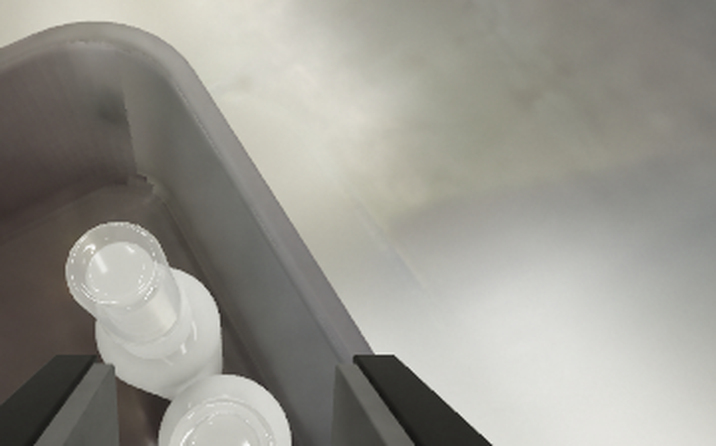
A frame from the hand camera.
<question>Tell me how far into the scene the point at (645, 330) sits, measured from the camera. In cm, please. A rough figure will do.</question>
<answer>30</answer>
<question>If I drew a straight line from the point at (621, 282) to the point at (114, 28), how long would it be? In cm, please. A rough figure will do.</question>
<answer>29</answer>
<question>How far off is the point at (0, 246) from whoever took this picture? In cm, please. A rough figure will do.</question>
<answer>21</answer>
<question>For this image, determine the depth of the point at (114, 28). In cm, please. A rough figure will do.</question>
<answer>18</answer>
